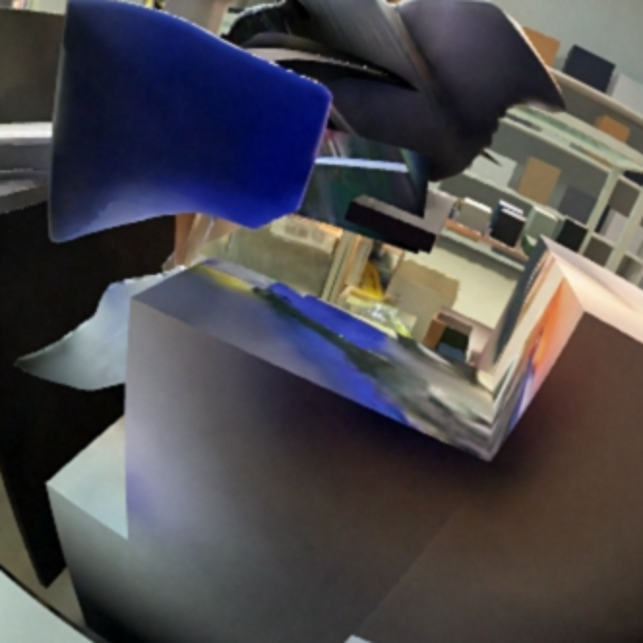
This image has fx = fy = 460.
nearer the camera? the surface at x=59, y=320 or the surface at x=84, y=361 The surface at x=84, y=361
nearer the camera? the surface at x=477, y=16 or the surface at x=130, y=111 The surface at x=130, y=111
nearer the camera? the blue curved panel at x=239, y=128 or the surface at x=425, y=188 The blue curved panel at x=239, y=128
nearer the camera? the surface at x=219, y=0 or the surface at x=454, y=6 The surface at x=454, y=6
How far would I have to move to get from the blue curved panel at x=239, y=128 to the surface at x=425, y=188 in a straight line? Roughly 165 mm
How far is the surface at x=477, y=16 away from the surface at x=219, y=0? Roughly 857 mm
